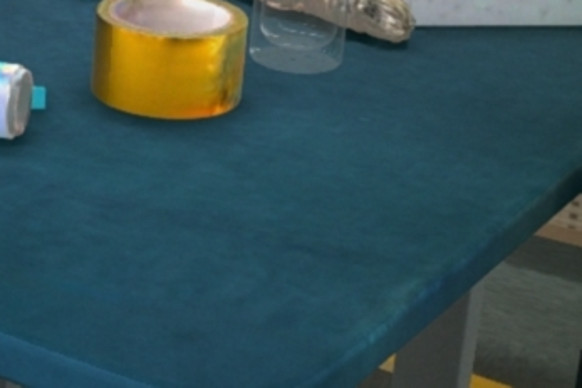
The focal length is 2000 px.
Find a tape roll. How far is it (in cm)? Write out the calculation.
Location: (176, 78)
Opposite edges: (94, 47), (244, 61)
Size in pixels = √((244 − 94)² + (61 − 47)²) = 151 px
True size ≈ 9.9 cm
Distance from the camera = focal length × true size / size in pixels = 2000 × 9.9 / 151 = 131.1 cm
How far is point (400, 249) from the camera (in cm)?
112.7
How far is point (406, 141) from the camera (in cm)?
128.6
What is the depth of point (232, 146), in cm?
125.6
